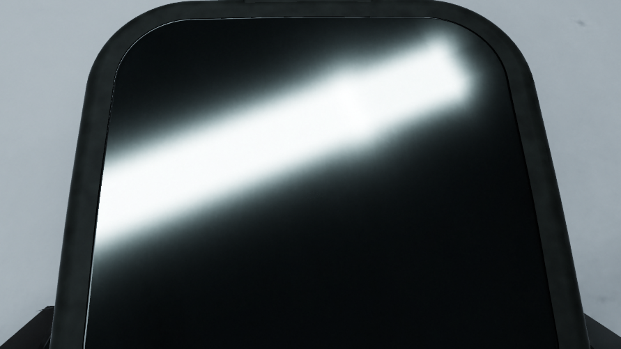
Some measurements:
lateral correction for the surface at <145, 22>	left
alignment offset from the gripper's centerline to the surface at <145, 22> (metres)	left 0.028, up 0.047
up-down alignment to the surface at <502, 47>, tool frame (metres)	up 0.045
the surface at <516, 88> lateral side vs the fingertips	right
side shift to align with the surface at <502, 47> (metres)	right 0.031
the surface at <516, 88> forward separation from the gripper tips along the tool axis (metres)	0.008
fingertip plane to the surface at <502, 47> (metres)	0.015
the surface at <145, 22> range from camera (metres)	0.122
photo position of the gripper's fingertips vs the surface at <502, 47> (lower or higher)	lower
